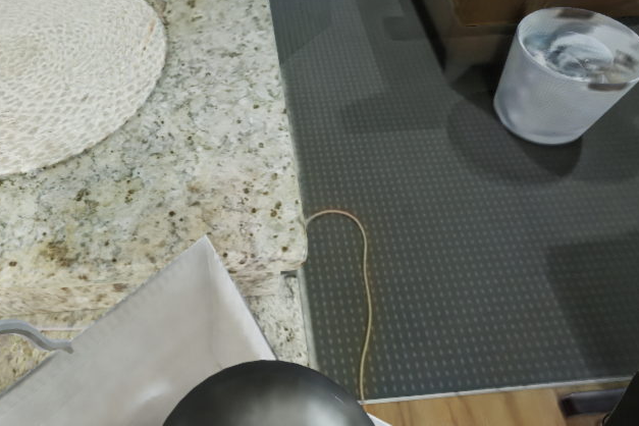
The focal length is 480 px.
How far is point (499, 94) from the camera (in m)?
1.800
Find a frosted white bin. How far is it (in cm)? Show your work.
Pixel: (558, 100)
Edges: (551, 145), (595, 12)
Span in the image = √((595 - 551)² + (145 - 12)²) = 140 px
Real span ≈ 48.7 cm
Distance = focal length · real span / span in the image = 480 · 48.7 / 140 = 167.0 cm
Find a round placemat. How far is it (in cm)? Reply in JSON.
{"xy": [58, 61], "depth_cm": 60.6}
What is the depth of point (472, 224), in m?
1.584
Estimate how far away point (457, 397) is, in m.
1.282
